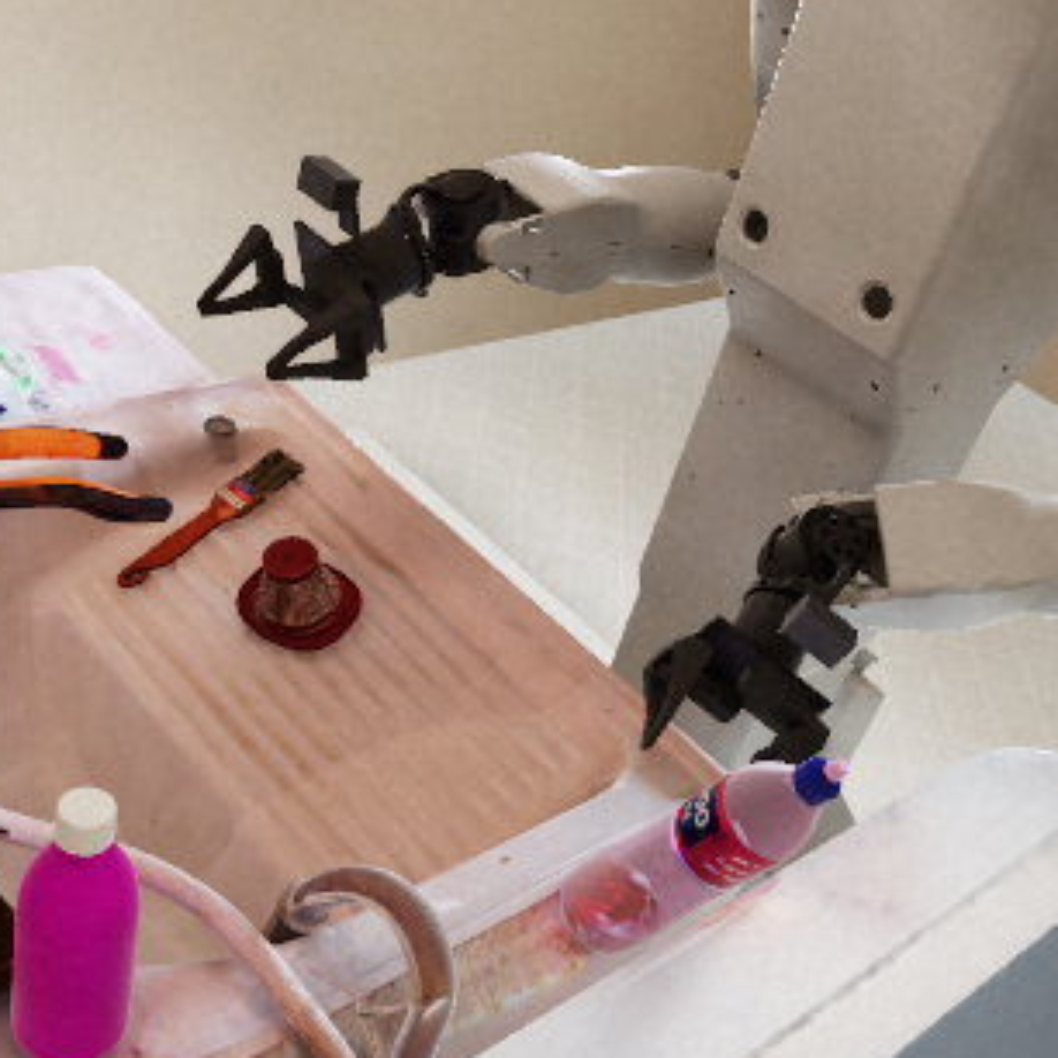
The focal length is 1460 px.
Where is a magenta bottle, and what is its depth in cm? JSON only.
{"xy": [95, 924], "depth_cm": 74.2}
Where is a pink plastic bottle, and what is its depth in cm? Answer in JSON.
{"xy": [620, 904], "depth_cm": 93.6}
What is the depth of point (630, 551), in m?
2.93
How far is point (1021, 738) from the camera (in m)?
2.76
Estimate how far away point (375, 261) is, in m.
1.10
